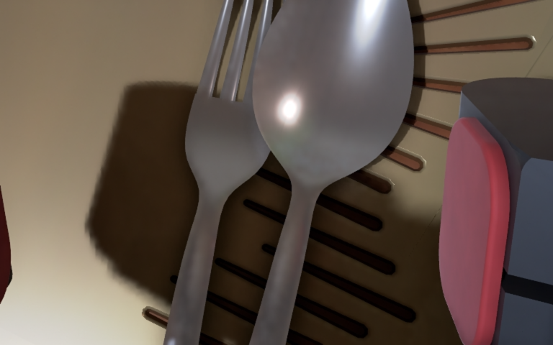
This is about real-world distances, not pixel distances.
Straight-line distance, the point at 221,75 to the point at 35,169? 5.9 centimetres
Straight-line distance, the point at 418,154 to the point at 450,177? 7.1 centimetres
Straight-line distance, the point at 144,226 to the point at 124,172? 1.6 centimetres
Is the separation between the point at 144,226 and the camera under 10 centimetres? no
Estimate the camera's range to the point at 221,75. 19.1 centimetres
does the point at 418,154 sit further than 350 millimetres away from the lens no
